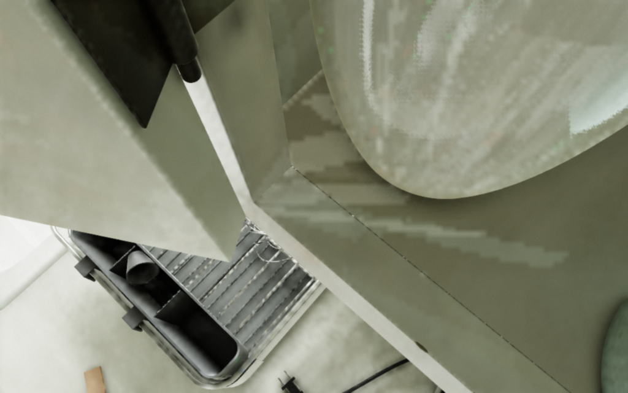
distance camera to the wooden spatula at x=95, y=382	615 millimeters
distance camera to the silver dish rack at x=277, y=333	524 millimeters
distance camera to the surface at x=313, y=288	538 millimeters
